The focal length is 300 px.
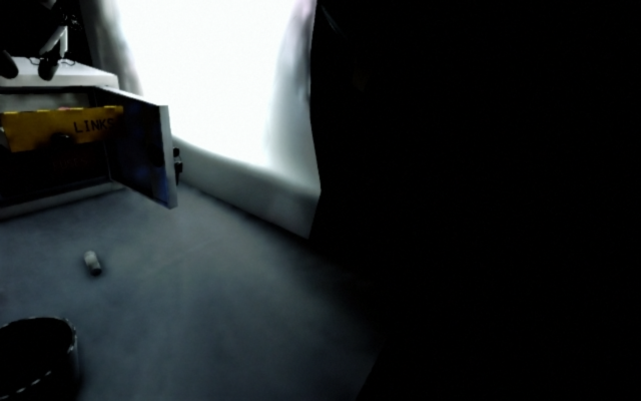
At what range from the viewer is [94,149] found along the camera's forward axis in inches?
26.63

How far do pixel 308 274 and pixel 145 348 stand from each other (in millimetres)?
258

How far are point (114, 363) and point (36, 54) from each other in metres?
0.412

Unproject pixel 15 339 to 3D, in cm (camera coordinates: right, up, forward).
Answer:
(-31.9, -14.5, 31.6)

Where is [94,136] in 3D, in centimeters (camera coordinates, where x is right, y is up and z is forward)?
(-39.4, 11.1, 52.7)

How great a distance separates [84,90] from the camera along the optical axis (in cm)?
62.1

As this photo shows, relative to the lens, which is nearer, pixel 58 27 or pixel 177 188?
pixel 58 27

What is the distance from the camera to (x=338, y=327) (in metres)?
0.440

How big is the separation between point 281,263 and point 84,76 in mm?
515

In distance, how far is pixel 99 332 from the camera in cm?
38.2

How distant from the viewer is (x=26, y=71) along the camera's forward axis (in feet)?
1.734

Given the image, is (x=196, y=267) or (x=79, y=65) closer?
(x=196, y=267)

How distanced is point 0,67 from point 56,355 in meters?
0.401

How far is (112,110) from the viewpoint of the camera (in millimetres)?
536

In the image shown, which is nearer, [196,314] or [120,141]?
[196,314]

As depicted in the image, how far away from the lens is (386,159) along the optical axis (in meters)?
0.849

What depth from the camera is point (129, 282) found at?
461 millimetres
